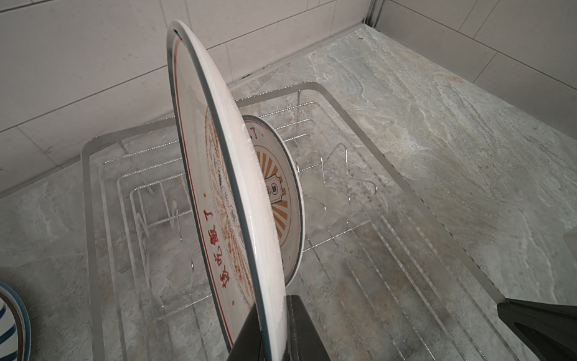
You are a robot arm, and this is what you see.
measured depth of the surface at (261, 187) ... 0.069m
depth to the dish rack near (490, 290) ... 0.241m
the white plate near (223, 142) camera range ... 0.059m
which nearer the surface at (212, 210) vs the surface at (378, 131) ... the surface at (212, 210)
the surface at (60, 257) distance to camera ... 0.324m
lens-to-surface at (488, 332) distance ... 0.323m
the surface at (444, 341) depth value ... 0.314m
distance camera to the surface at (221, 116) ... 0.061m
